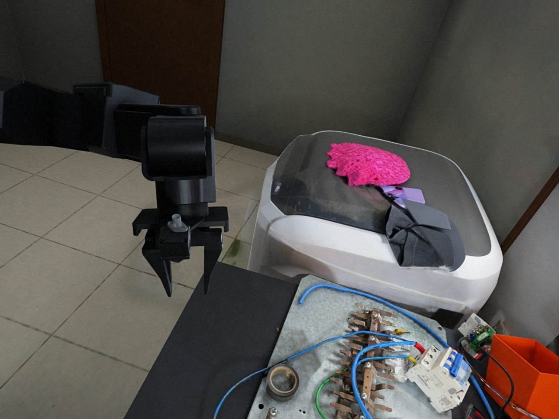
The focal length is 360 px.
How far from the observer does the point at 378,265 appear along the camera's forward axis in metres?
0.735

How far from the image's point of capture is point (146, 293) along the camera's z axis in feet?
5.439

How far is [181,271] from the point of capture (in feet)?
5.922

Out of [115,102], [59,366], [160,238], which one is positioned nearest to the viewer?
[160,238]

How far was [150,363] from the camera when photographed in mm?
1403

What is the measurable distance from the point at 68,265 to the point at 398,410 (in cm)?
165.1

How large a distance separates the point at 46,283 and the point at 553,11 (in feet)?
6.894

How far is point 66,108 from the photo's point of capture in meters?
0.559

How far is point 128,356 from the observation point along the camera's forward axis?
140.8 cm

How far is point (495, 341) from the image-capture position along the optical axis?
2.085 ft

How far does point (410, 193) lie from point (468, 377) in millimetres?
412

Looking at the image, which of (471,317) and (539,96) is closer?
(471,317)

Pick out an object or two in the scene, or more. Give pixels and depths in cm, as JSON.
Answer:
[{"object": "pink cloth", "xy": [370, 160], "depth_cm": 90.8}, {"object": "dark cloth", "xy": [412, 230], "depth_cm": 73.3}, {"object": "dark grey tape roll", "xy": [288, 369], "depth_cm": 57.6}, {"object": "blue wire", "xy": [391, 305], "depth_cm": 74.6}]

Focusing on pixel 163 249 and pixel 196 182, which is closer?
pixel 163 249

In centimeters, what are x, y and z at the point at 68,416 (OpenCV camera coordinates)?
(-71.4, 70.1, 120.8)

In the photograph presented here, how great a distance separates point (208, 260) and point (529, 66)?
1120 mm

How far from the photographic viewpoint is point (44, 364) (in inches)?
52.32

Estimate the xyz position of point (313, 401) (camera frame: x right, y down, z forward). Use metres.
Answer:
(0.053, 0.302, 0.563)
